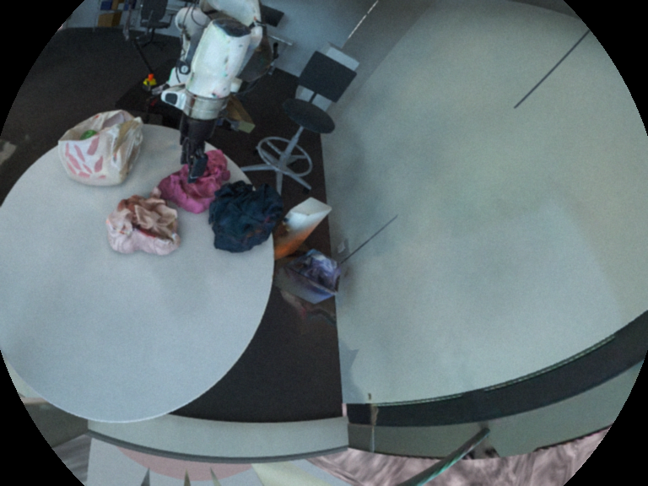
Prompt: At what distance from the camera does the dark blue cloth at (242, 220) appear? A rough figure will do.
Response: 64 centimetres

Prompt: Can you tell if the bag at (122, 147) is more than 20 centimetres away from the camera?
Response: yes

Prompt: How far back from the lens is the point at (93, 234)? A rough figure will do.
Response: 41 centimetres

